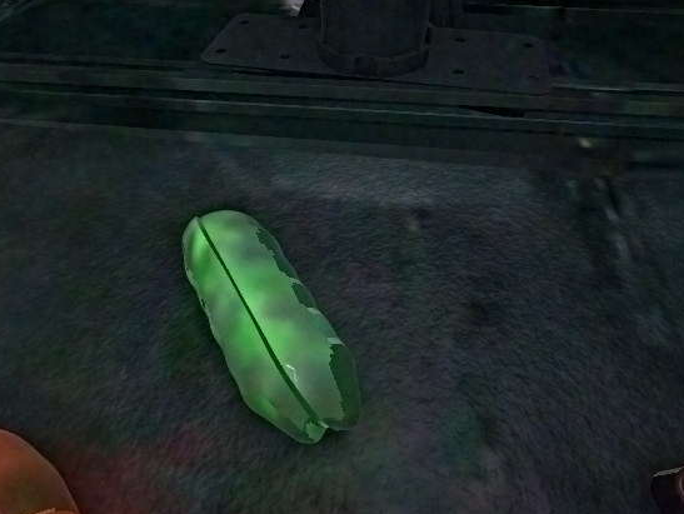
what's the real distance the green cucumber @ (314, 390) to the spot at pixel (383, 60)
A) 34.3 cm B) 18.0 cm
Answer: B)
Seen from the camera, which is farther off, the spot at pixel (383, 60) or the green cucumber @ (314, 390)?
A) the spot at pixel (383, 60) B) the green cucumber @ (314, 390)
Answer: A)
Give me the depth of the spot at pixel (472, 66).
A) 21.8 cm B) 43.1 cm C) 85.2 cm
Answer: A)
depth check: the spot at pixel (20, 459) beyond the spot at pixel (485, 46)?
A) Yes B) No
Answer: B)
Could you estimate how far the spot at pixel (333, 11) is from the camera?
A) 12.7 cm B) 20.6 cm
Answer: B)
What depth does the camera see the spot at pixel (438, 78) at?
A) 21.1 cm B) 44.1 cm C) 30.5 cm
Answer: A)
